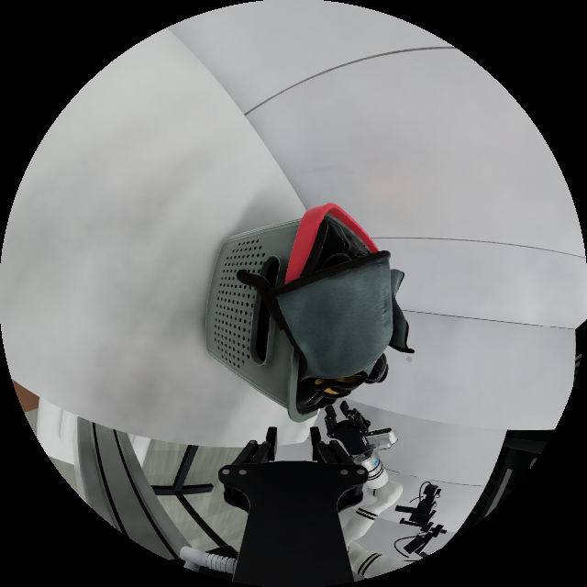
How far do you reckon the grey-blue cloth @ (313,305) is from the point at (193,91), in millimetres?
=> 427 mm
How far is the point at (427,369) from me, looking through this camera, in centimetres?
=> 60.3 cm
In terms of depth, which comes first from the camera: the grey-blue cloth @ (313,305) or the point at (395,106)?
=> the grey-blue cloth @ (313,305)
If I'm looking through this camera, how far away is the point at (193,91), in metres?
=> 0.203 m
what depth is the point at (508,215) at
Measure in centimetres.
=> 22.5 cm
